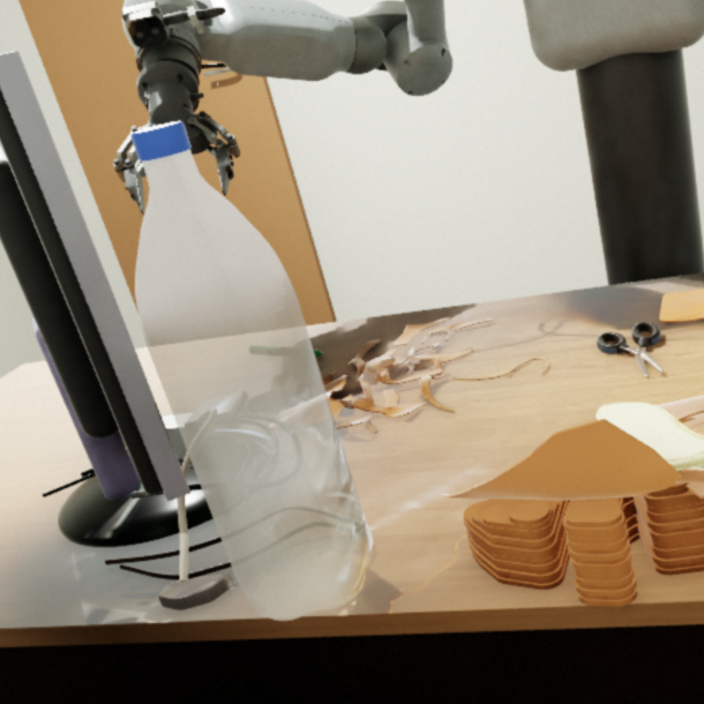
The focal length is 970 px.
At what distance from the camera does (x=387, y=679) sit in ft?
2.35

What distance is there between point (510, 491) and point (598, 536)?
60 mm

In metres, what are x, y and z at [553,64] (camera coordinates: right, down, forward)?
(0.238, -0.335, 1.154)

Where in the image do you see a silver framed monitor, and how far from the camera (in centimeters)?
(96,366), 71.0 centimeters

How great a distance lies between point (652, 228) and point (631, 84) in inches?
6.77

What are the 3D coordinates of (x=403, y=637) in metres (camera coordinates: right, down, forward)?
(0.038, 0.210, 0.695)

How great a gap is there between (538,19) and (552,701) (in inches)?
30.95

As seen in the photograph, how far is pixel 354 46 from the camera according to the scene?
54.00 inches

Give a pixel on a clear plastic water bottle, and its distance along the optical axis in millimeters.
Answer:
(291,474), 623 millimeters

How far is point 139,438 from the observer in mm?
729

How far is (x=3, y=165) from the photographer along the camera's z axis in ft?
2.37

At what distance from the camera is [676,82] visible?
3.754ft

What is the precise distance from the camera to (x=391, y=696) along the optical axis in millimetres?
722

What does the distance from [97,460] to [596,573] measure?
47.6 centimetres

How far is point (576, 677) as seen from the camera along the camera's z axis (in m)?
0.66

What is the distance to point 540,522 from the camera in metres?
0.60
